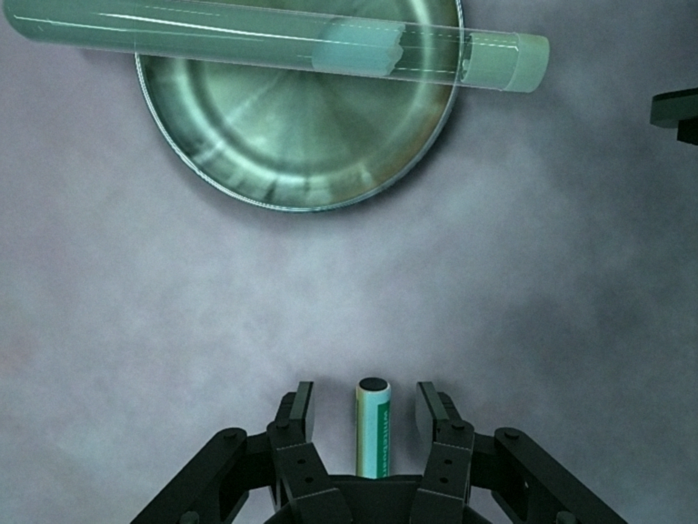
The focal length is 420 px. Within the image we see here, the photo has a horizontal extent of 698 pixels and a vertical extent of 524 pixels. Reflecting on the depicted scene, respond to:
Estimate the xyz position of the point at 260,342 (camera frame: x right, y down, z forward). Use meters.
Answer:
(-0.044, 0.040, 0.209)

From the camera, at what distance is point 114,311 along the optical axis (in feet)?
0.680

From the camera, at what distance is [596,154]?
0.640 ft

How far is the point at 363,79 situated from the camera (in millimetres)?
189

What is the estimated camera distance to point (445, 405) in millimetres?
184

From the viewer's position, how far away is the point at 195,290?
0.675ft

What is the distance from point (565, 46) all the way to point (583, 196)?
0.222 ft

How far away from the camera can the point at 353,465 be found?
21.9 cm

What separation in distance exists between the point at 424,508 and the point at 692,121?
0.390ft

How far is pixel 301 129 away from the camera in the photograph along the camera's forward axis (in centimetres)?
19.3

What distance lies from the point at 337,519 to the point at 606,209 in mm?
181

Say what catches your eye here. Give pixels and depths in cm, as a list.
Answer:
- clear capped tube (134,17): 15.4 cm

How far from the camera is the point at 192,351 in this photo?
0.690ft

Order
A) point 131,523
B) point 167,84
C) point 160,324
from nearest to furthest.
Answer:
point 131,523 → point 167,84 → point 160,324

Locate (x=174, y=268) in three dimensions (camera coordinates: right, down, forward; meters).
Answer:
(-0.085, 0.003, 0.204)

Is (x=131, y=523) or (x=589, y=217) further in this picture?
(x=589, y=217)

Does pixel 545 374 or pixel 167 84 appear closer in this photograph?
pixel 167 84
